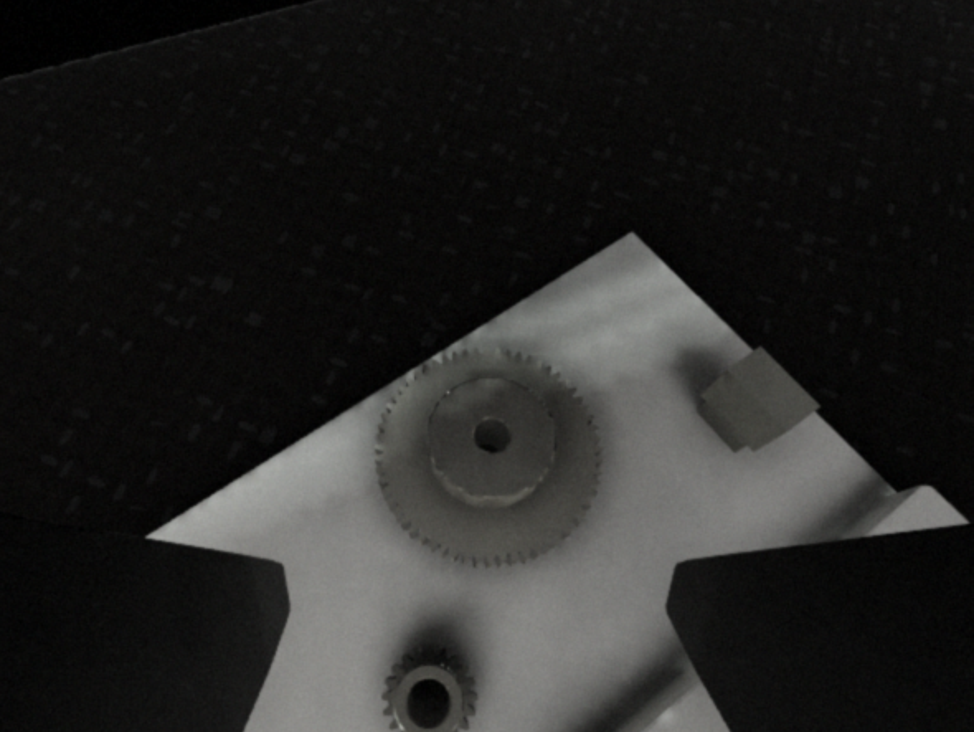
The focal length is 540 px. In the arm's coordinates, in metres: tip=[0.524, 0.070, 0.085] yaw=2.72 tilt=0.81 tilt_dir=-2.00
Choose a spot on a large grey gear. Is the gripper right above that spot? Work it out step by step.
Large grey gear: pixel (535, 514)
Where the gripper would land: (467, 600)
Offset right in the picture ≈ 0.018 m
Offset up in the picture ≈ 0.021 m
Picture right, in the arm's axes = (cos(yaw), sin(yaw)) = (cos(2.72), sin(2.72)) = (-0.912, 0.409)
Picture up, in the arm's axes = (-sin(yaw), cos(yaw)) = (-0.409, -0.912)
Move = offset right × picture right + offset up × picture up = 0.018 × (-0.912, 0.409) + 0.021 × (-0.409, -0.912) = (-0.025, -0.012) m
New position = tip + move = (0.524, 0.070) + (-0.025, -0.012) = (0.499, 0.058) m
Distance to move = √((-0.025)² + (-0.012)²) = 0.028 m
Lined up (within 0.02 m)? 0.028 ≥ 0.02, so no
